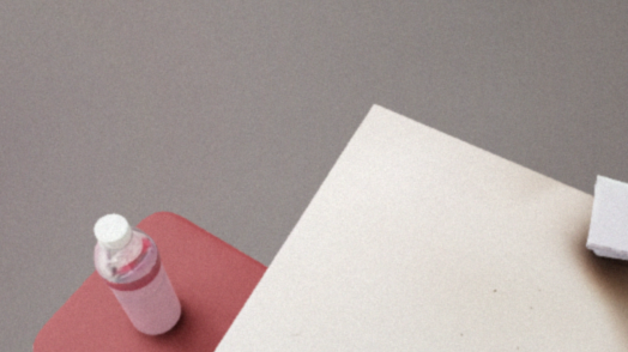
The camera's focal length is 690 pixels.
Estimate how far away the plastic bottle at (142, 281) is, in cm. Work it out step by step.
Physical size ≈ 6.1 cm
Endpoints: (115, 294), (165, 271)
Size in the image = √((165 - 115)² + (294 - 271)²) = 55 px
Distance = focal length · physical size / size in the image = 690 · 6.1 / 55 = 76.5 cm
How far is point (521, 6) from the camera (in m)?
1.89
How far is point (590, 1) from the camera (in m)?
1.92
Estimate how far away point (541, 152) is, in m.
1.65
